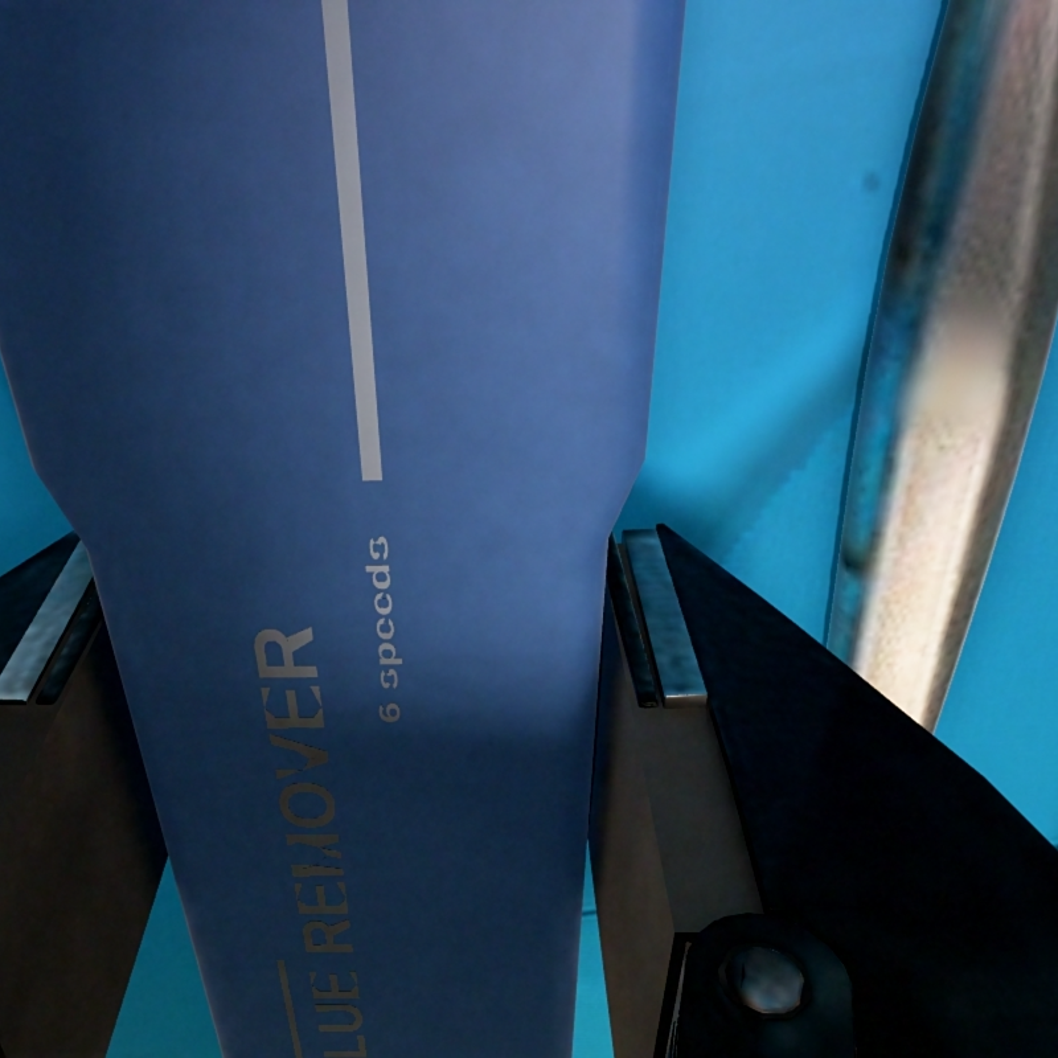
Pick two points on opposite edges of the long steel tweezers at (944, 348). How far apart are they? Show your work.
Physical span ≈ 1.6 cm
Edge pixels: (872, 332), (1044, 371)
Apparent span = √((1044 - 872)² + (371 - 332)²) = 176 px
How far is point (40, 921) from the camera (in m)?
0.06
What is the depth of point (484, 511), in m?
0.06
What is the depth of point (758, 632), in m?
0.07
